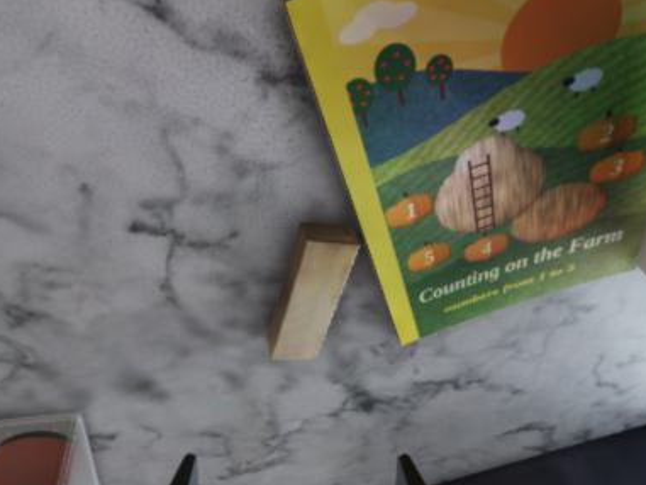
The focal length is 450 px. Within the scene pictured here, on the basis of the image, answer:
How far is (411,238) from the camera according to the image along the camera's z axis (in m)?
0.21

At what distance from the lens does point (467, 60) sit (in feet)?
0.51

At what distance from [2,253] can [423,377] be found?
24.5 centimetres

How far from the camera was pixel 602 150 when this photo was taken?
7.56 inches

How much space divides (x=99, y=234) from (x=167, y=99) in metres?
0.07

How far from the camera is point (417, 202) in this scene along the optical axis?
0.637 feet

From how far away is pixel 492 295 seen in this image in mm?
249

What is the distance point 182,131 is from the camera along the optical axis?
15.4 cm

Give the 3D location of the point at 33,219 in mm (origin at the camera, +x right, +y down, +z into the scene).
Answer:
(-111, -10, 161)

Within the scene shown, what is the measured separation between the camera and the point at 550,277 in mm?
247

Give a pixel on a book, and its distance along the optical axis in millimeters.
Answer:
[455, 124], 172 millimeters

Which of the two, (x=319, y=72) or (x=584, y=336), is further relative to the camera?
(x=584, y=336)

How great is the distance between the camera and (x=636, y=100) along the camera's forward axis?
0.18 metres

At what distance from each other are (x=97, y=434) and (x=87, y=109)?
197mm

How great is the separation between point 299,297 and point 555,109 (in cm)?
12.9

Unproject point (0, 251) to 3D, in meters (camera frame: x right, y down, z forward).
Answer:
(-0.127, 0.002, 0.166)

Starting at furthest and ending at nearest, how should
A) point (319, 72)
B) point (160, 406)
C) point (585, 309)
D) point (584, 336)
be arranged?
point (584, 336) > point (585, 309) > point (160, 406) > point (319, 72)

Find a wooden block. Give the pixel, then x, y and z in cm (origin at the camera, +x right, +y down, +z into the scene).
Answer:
(294, 334), at (-1.6, 4.2, 21.9)
